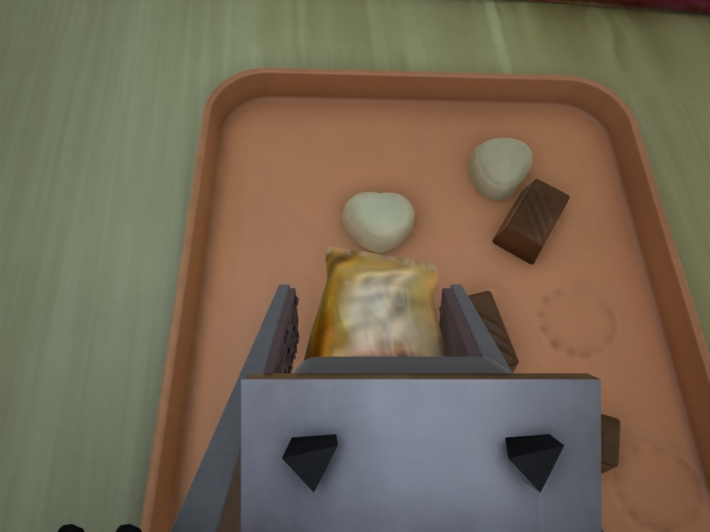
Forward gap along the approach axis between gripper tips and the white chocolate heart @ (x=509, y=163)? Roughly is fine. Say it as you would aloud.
four inches

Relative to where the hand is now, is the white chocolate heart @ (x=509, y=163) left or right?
right

